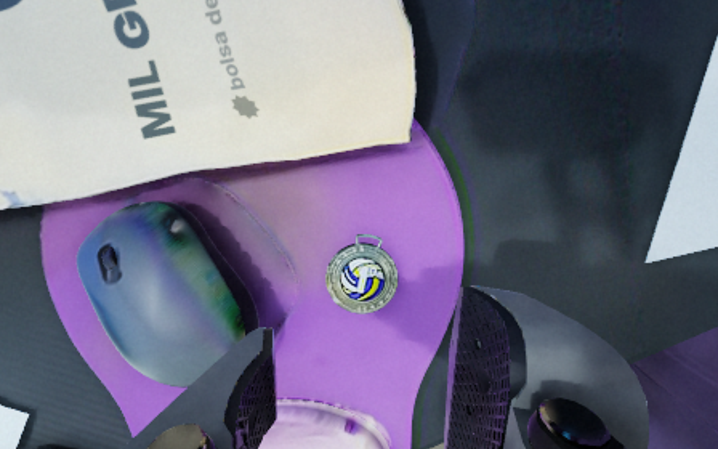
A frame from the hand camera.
Prompt: Please tell me the depth of the spot at (47, 419) as seen from the camera. Measure in centimetres.
Response: 15.8 centimeters

Prompt: Is the silver medal near (354, 276) farther from the camera than the computer mouse near (191, 286), or is it the other way around?
Response: The silver medal

Prompt: What distance is the spot at (672, 287) from the camera at? Measure in centimetres.
Response: 15.8 centimeters

Prompt: I need the actual distance from the spot at (32, 223) to the silver medal near (354, 276), not the on-screen one. Measure in centimetres.
Response: 16.3 centimeters

Prompt: Work out how far the spot at (319, 88) is from the camera's viewpoint. Measure in centimetres.
Response: 12.2 centimeters

Prompt: If you stretched a string from the spot at (319, 88) straight to the computer mouse near (191, 286), how long would it be? Measure in centimetres.
Response: 9.6 centimeters

Prompt: Distance of the spot at (32, 223) from the lens? Measure in centimetres.
Response: 14.9 centimeters

Prompt: Compare the spot at (686, 393) with the spot at (603, 252): which one is closer to the camera?
Response: The spot at (603, 252)

